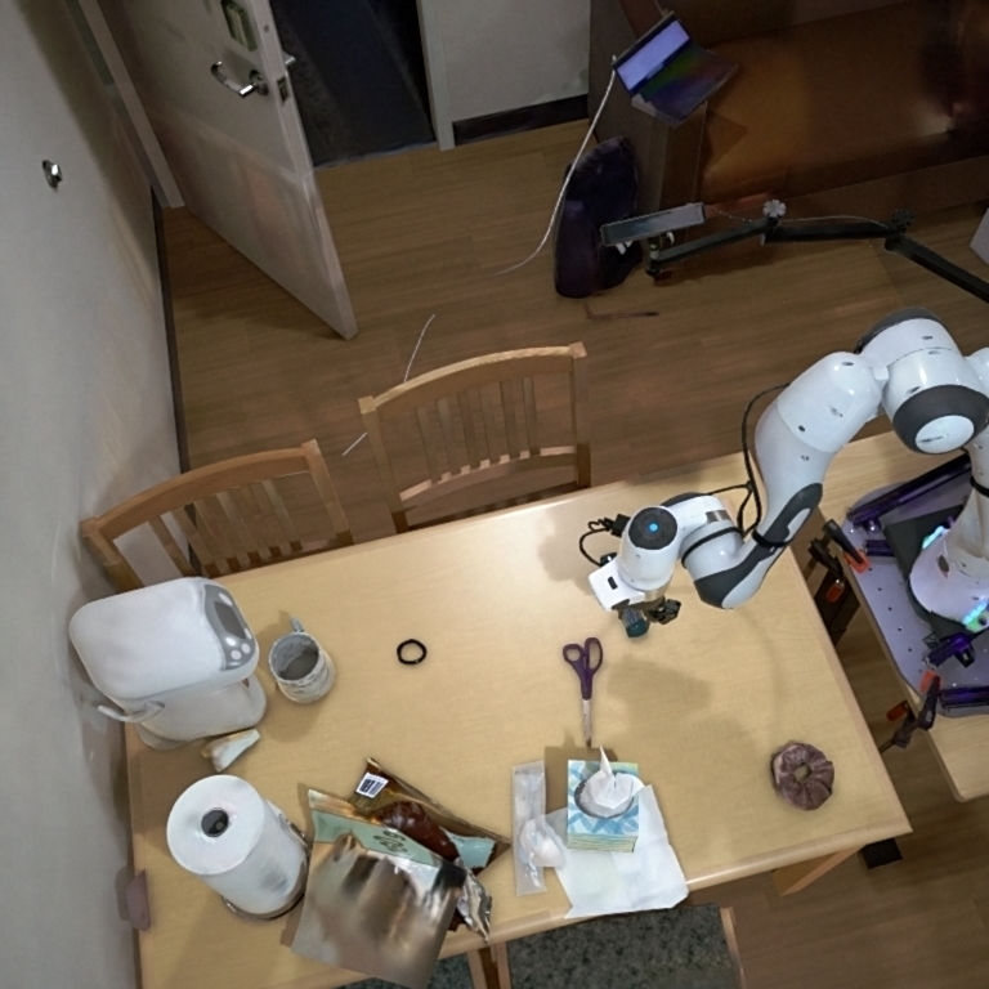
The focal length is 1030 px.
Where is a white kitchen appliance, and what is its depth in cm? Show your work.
Location: (151, 638)
Edges: (95, 685), (256, 640)
Apparent span = √((256 - 95)² + (685 - 640)²) = 167 px
Actual span ≈ 26.2 cm
Distance = focal length · actual span / apparent span = 1030 · 26.2 / 167 = 161.6 cm
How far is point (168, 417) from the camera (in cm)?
290.3
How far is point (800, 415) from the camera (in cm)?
135.6
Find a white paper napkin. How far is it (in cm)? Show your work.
Location: (662, 882)
Edges: (559, 877), (668, 840)
Apparent span = √((668 - 559)² + (877 - 840)²) = 115 px
Actual span ≈ 18.9 cm
Distance = focal length · actual span / apparent span = 1030 · 18.9 / 115 = 169.3 cm
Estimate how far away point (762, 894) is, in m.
2.375
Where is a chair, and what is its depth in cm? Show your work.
Location: (370, 410)
Edges: (374, 461), (589, 409)
Apparent span = √((589 - 374)² + (461 - 409)²) = 221 px
Actual span ≈ 47.0 cm
Distance = focal length · actual span / apparent span = 1030 · 47.0 / 221 = 219.0 cm
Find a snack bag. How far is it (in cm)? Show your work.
Location: (368, 877)
Edges: (309, 874), (450, 921)
Apparent span = √((450 - 309)² + (921 - 874)²) = 149 px
Actual span ≈ 24.5 cm
Distance = focal length · actual span / apparent span = 1030 · 24.5 / 149 = 169.4 cm
